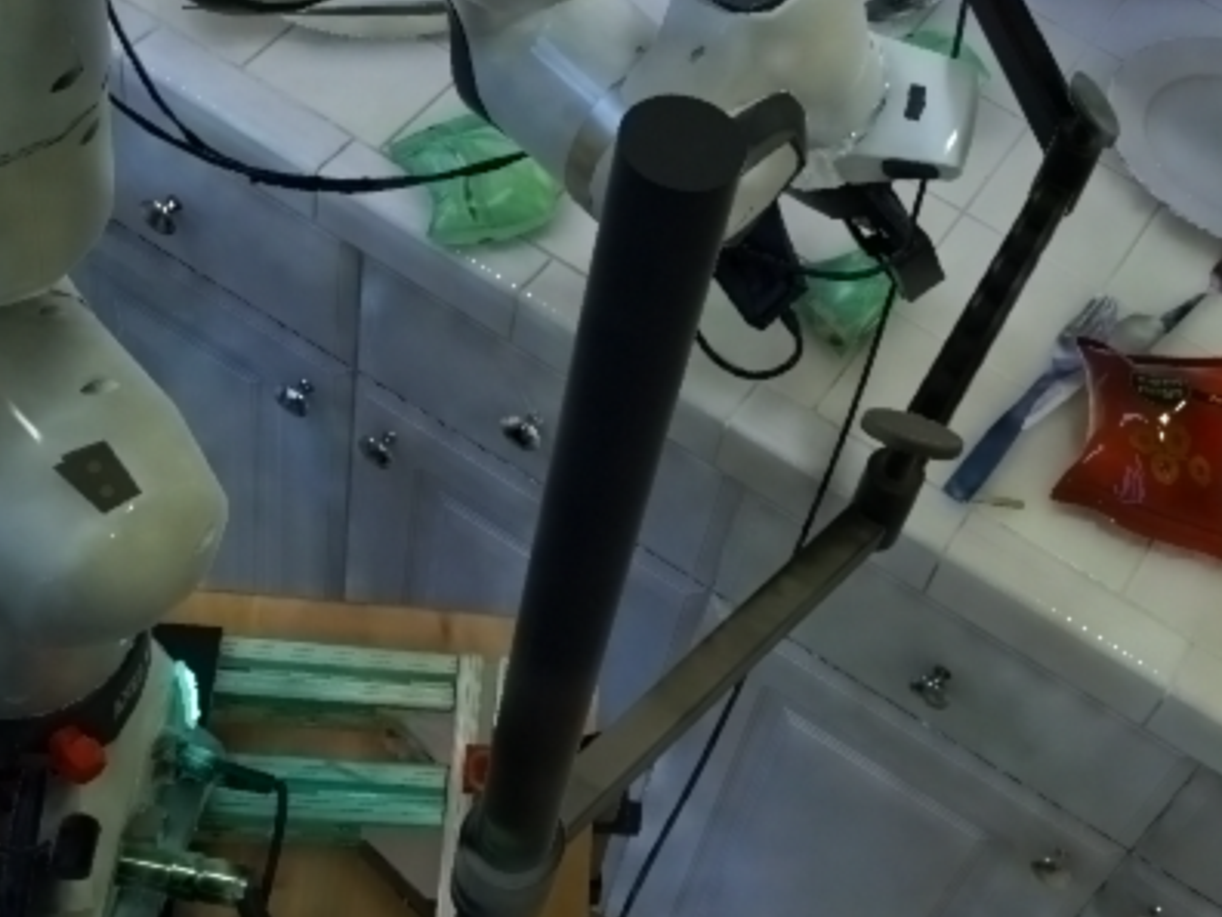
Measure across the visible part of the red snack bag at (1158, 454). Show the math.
True span ≈ 11.8 cm
Edges: (1144, 537), (1175, 358)
Span in pixels = √((1175 − 1144)² + (537 − 358)²) = 182 px
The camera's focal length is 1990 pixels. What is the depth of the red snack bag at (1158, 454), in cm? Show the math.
Depth = focal length × true span / span in pixels = 1990 × 11.8 / 182 = 129.0 cm
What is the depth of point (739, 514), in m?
1.320
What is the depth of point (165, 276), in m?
1.480
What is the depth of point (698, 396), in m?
1.235
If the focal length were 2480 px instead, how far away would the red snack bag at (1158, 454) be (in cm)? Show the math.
Depth = focal length × true span / span in pixels = 2480 × 11.8 / 182 = 160.8 cm
